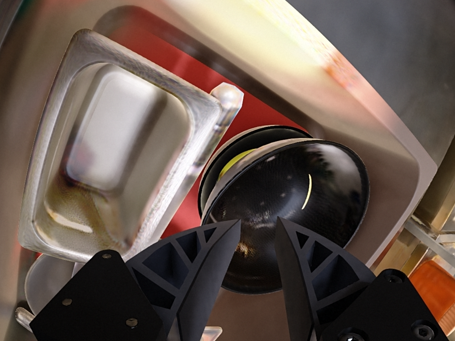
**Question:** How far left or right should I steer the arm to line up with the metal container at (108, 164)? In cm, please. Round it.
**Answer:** 16 cm to the left.

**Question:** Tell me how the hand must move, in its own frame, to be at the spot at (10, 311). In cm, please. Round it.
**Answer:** 33 cm to the left, 20 cm down, 5 cm forward.

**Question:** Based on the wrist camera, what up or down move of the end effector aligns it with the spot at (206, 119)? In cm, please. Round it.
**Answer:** 4 cm up.

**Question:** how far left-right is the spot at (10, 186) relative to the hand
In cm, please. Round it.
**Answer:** 20 cm to the left.

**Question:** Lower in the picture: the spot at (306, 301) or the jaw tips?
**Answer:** The spot at (306, 301).

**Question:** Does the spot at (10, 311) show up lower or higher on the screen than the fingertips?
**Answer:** Lower.

